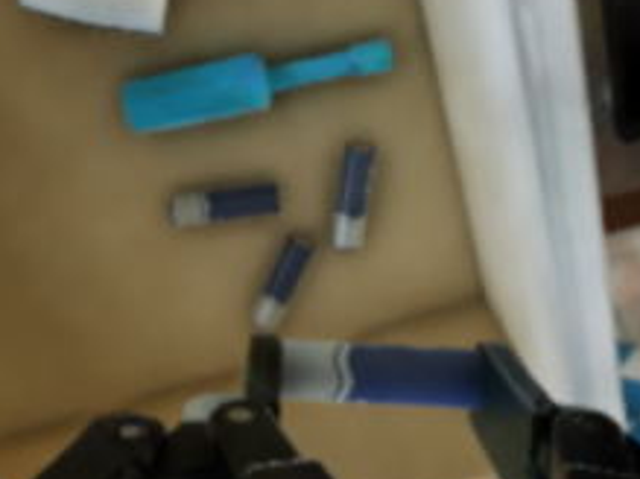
How far back from the lens is the large battery at <407, 386>?
163 mm
What's the distance from my viewpoint to point <305, 386>?
162 mm
Need to know the nearer one: point <51, 45> or point <127, 302>.
Point <51, 45>
What distance separates point <474, 74> from the camera?
238 mm
What's the distance from my viewpoint to point <27, 354>?
349 mm
